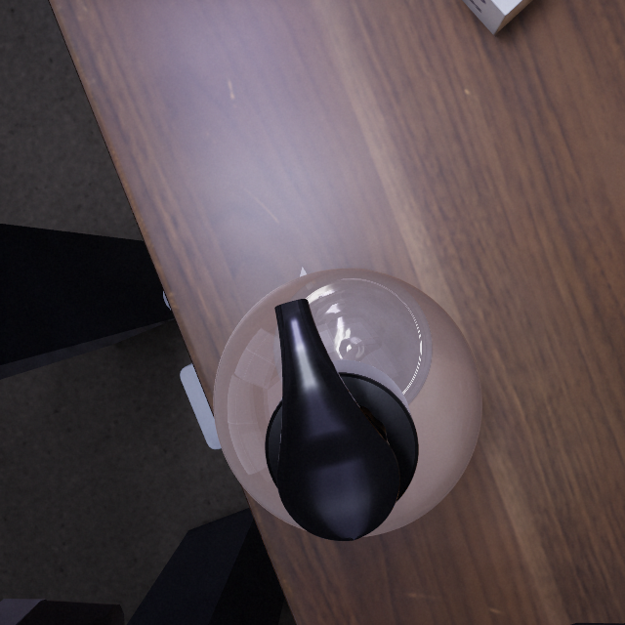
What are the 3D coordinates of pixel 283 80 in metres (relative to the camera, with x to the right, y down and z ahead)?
(-0.013, -0.102, 0.300)

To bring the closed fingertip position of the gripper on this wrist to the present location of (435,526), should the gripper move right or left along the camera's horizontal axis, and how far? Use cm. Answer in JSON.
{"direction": "right", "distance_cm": 5.2}

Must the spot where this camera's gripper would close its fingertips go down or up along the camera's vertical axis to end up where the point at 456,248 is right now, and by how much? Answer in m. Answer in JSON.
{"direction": "up", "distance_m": 0.073}

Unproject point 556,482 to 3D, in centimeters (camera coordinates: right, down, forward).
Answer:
(10.9, 7.6, 30.3)

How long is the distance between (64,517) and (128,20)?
112.5 cm

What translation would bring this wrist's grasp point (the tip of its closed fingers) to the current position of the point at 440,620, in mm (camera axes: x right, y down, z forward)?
(55, 96, 223)

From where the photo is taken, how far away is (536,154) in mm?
295

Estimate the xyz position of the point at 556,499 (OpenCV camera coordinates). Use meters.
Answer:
(0.109, 0.083, 0.304)

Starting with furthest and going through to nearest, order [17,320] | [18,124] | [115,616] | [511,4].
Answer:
[18,124] → [17,320] → [511,4] → [115,616]

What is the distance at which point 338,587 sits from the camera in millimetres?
314

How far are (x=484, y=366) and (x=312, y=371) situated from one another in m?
0.205

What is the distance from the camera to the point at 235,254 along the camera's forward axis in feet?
1.007

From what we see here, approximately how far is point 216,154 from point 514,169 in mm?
131

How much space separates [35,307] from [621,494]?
581mm

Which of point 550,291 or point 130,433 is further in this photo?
point 130,433

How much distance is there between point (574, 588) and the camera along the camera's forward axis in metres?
0.306

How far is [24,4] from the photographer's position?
1.184 metres

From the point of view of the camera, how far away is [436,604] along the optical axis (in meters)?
0.311

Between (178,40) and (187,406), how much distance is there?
966mm

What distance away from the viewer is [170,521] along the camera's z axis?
1227 mm

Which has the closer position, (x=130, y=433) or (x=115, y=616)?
(x=115, y=616)

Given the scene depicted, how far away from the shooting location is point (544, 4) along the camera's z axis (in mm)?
290

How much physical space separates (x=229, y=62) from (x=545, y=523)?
0.249 meters

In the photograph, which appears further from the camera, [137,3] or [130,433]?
[130,433]

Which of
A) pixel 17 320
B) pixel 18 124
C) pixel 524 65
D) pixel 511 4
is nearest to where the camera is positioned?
pixel 511 4

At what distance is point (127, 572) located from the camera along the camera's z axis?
1.239 meters

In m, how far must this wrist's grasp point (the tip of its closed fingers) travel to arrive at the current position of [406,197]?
0.235
